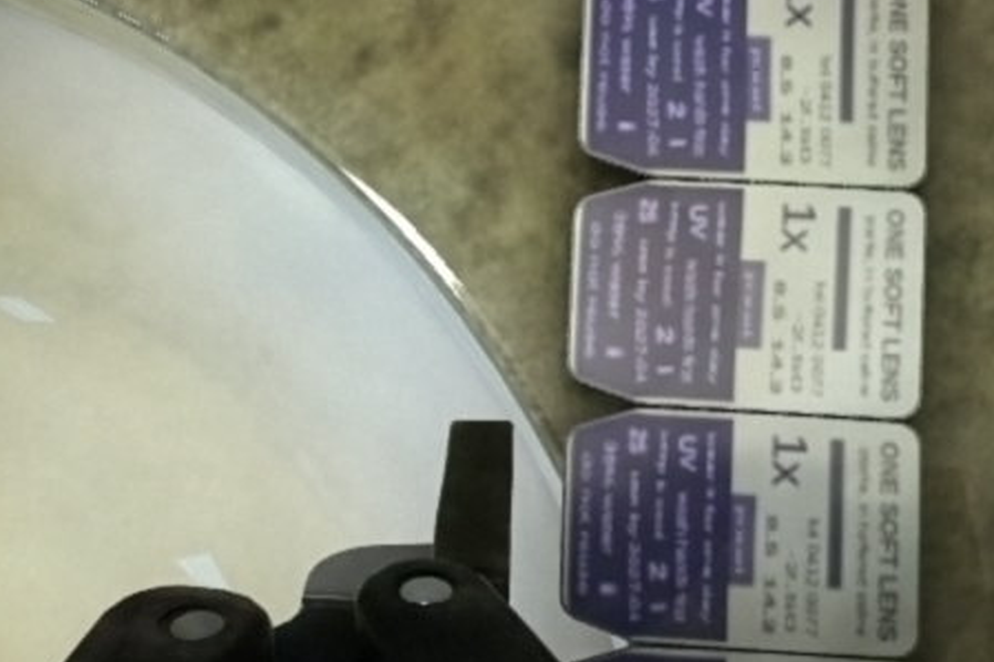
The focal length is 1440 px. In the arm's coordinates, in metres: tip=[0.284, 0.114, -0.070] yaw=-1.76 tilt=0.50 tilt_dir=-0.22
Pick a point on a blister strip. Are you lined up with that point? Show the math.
Blister strip: pixel (694, 306)
Spot straight below the gripper: (748, 492)
Offset right in the image ≈ -0.006 m
Offset up in the image ≈ 0.023 m
Image right, in the arm's axes = (cos(yaw), sin(yaw)) = (cos(-1.76), sin(-1.76)) = (-0.188, -0.982)
Image up, in the arm's axes = (-sin(yaw), cos(yaw)) = (0.982, -0.188)
Move = offset right × image right + offset up × image up = -0.006 × (-0.188, -0.982) + 0.023 × (0.982, -0.188) = (0.024, 0.002) m
Target = tip + move = (0.284, 0.114) + (0.024, 0.002) = (0.308, 0.116) m
Length of the move = √(0.024² + 0.002²) = 0.024 m
Lined up (within 0.02 m)? 0.024 ≥ 0.02, so no
